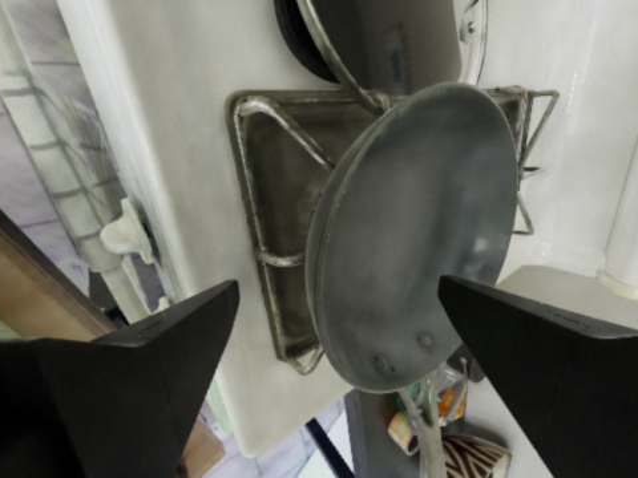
the oven door handle at (17, 63) distance from lens - 0.181 m.
foreground pick, the frying pan at (414, 191) vs the stove knob at (118, 240) - The stove knob.
the spot at (144, 279) depth - 0.929 m.
point-to-point distance the oven door handle at (17, 63)–the stove knob at (118, 240) - 0.160 m.
camera-to-stove grate at (515, 88) distance - 0.303 m.
the spot at (55, 69) camera depth - 0.687 m.
the spot at (160, 433) range from camera - 0.059 m.
est. distance the spot at (160, 433) to the spot at (144, 279) - 1.080 m.
